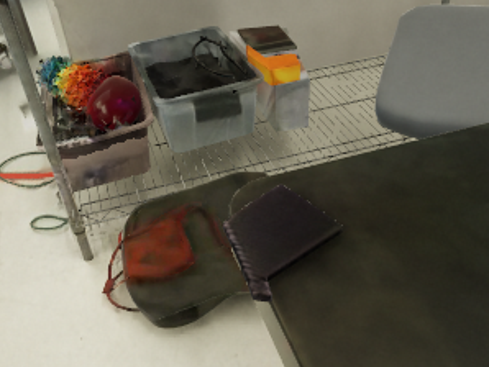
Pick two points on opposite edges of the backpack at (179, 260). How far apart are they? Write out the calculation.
Real span ≈ 31.8 cm
Endpoints: (169, 329), (191, 186)
Span in pixels = √((191 - 169)² + (329 - 186)²) = 145 px
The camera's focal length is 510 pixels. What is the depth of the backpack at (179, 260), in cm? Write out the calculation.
Distance = focal length · real span / span in pixels = 510 · 31.8 / 145 = 111.8 cm
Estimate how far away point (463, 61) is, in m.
0.837
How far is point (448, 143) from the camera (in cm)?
17.8
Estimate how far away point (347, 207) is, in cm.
15.6
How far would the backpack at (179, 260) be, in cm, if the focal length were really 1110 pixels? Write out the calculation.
Distance = focal length · real span / span in pixels = 1110 · 31.8 / 145 = 243.4 cm
